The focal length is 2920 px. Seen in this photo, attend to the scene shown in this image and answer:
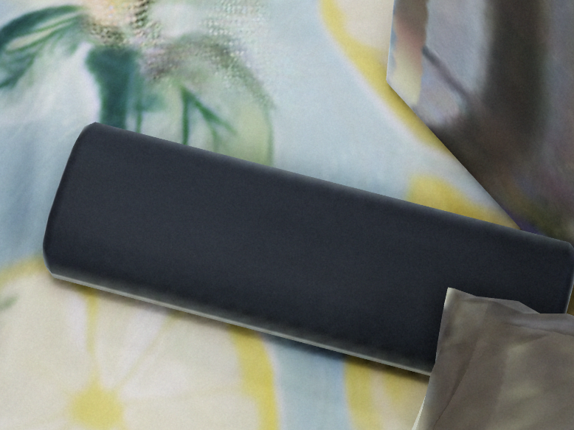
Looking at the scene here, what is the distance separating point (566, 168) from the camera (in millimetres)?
526

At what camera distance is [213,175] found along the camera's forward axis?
54.4 centimetres

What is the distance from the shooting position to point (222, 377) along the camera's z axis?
21.42 inches

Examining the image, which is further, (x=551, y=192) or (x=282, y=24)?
(x=282, y=24)

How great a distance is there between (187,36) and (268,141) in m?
0.029

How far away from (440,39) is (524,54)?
0.030 m

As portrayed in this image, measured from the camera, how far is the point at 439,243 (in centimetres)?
53.8

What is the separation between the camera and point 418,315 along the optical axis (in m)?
0.532

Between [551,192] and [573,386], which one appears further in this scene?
[551,192]

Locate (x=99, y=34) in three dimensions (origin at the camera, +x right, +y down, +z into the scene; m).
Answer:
(-0.037, -0.036, 0.580)

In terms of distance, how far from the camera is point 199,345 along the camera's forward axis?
0.547m

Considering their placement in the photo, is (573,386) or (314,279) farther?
(314,279)

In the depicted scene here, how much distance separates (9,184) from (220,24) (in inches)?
2.16

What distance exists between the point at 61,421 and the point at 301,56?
0.301 feet

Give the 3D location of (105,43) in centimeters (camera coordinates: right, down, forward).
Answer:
(-3.6, -3.4, 57.9)

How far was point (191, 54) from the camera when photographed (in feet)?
1.896

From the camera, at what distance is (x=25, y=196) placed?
1.842ft
